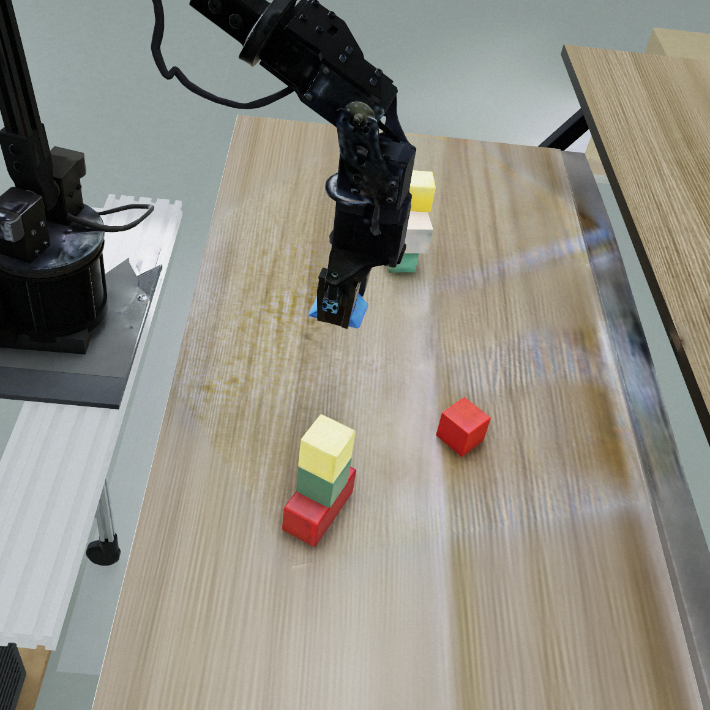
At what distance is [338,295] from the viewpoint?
601 mm

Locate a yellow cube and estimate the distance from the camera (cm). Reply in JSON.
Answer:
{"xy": [328, 437], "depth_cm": 60.0}

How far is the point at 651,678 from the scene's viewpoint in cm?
59.9

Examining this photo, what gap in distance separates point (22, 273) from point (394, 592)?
0.38 m

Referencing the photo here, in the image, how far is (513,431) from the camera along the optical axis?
2.449 ft

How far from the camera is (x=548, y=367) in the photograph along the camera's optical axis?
0.81m

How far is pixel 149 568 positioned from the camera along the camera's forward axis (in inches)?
24.23

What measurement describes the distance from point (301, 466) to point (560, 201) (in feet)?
1.79

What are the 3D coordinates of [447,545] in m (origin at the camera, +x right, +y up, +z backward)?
(0.070, -0.144, -0.657)

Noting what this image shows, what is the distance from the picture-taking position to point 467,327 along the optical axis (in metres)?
0.83

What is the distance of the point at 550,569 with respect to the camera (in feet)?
2.14

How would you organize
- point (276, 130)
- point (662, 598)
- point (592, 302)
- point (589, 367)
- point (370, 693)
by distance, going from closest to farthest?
1. point (370, 693)
2. point (662, 598)
3. point (589, 367)
4. point (592, 302)
5. point (276, 130)

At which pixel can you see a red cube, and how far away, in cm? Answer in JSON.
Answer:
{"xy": [463, 437], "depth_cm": 70.6}

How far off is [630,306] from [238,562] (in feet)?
1.59

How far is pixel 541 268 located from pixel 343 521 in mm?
392

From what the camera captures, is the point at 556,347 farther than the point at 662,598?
Yes

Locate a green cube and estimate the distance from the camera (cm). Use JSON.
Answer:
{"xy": [314, 485], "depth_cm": 62.2}

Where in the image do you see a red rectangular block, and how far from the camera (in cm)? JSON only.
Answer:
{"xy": [306, 514], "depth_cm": 62.7}

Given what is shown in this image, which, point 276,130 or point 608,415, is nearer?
point 608,415

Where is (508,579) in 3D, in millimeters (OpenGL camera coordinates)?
(114, -166, -642)

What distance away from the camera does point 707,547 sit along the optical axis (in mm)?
670
